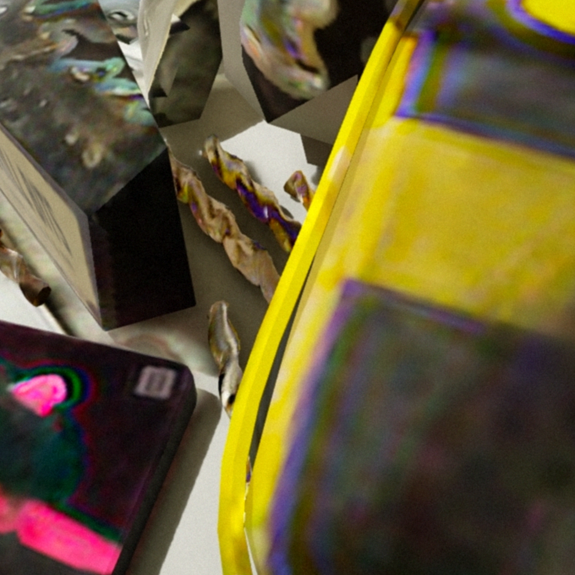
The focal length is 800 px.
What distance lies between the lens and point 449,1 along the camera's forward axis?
0.410 feet

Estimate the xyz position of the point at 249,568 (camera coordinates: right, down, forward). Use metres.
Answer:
(-0.004, 0.032, 0.092)

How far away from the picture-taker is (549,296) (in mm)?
98

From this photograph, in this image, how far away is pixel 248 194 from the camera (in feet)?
0.790

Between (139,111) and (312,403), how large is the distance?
10.8 centimetres

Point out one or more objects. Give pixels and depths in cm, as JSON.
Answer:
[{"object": "drill bit case", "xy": [47, 103], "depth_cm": 19.5}]

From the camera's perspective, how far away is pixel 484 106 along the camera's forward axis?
0.369 ft

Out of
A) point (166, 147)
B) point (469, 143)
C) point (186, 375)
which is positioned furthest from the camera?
point (186, 375)

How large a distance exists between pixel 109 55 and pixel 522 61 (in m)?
0.113

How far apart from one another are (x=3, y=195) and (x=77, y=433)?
0.094 meters

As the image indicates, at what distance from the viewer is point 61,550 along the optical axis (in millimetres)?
171

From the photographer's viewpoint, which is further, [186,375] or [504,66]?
[186,375]

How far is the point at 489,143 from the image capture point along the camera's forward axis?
0.359 feet

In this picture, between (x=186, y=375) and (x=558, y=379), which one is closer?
(x=558, y=379)

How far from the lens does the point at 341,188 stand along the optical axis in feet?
0.362

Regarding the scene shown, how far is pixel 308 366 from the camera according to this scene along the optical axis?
101 millimetres

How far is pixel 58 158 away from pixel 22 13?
0.054m

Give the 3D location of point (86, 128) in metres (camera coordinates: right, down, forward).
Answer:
(-0.047, -0.037, 0.187)
